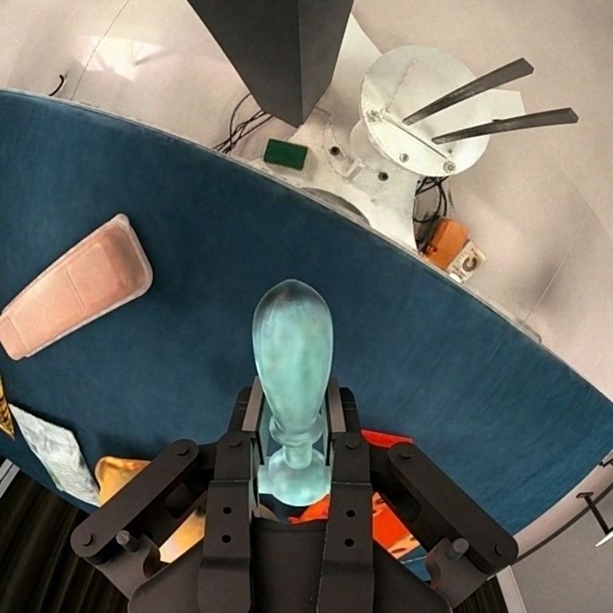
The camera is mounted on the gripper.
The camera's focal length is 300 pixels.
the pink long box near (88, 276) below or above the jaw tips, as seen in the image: above
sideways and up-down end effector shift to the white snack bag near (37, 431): left 0.311 metres and down 0.132 metres
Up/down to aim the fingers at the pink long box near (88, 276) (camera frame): up
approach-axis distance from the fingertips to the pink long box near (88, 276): 0.037 metres
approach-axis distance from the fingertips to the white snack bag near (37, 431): 0.043 metres
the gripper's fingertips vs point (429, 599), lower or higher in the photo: higher
